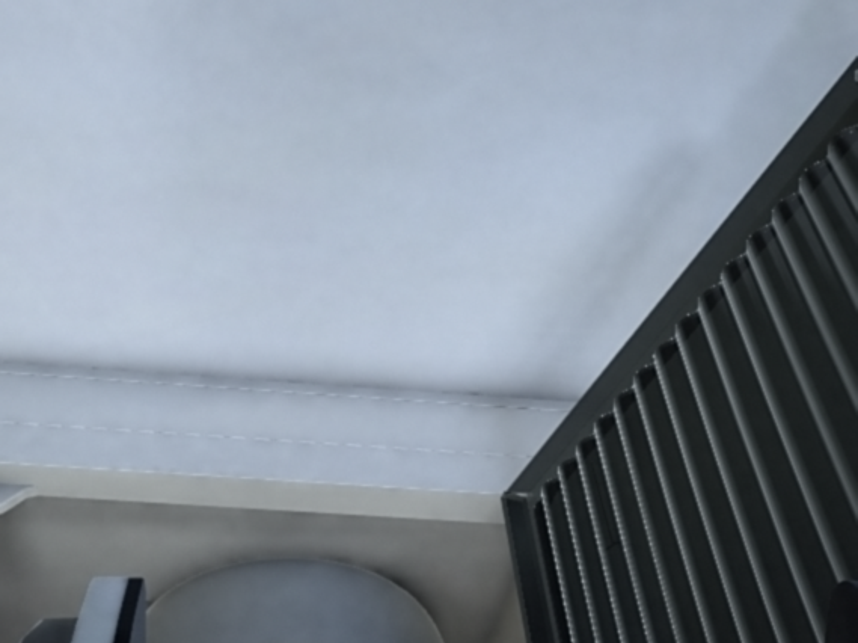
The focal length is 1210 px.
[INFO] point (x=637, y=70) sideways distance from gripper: Right 8.9 centimeters
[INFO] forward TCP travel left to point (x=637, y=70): 20.9 centimeters
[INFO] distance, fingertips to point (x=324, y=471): 25.3 centimeters
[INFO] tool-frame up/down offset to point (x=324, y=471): Down 6.7 centimeters
